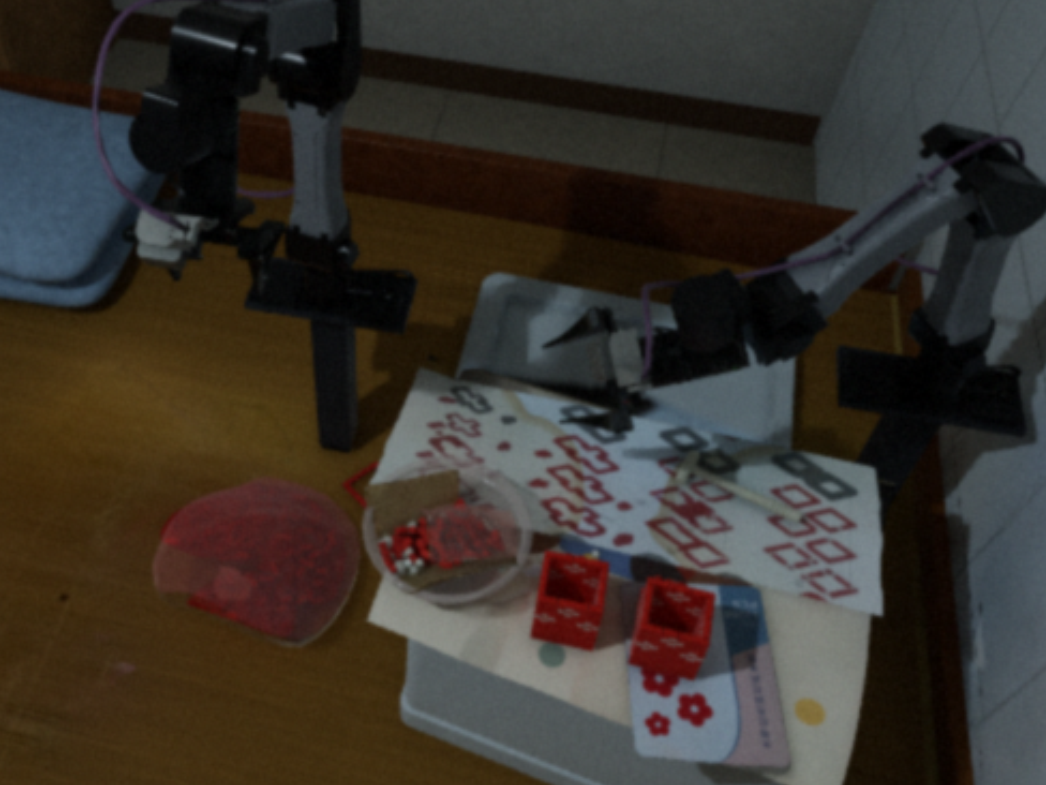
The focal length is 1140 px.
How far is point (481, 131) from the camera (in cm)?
307.1
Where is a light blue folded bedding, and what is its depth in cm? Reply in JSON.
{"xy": [26, 191], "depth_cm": 199.5}
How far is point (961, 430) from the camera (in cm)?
170.1
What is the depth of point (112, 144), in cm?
209.1
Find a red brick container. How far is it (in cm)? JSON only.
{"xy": [556, 614], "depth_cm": 121.4}
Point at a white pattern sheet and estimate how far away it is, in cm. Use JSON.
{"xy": [577, 505], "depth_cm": 137.8}
